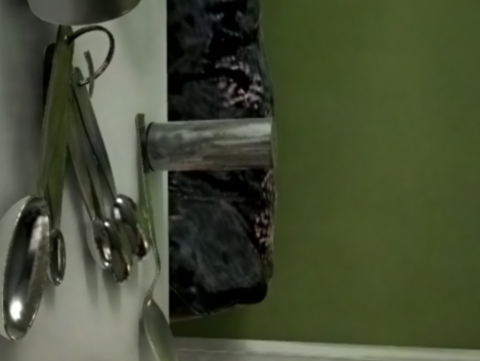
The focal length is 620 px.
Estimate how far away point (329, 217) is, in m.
0.966
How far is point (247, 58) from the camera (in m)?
0.871
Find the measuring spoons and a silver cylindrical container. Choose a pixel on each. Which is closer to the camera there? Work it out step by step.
Measuring spoons: at (10, 275), depth ≈ 23.1 cm
Silver cylindrical container: at (221, 142), depth ≈ 37.8 cm
Comparison: 23.1 < 37.8
Closer to the camera: measuring spoons
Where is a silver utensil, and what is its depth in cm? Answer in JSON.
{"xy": [154, 312], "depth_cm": 39.0}
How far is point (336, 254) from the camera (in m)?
0.958
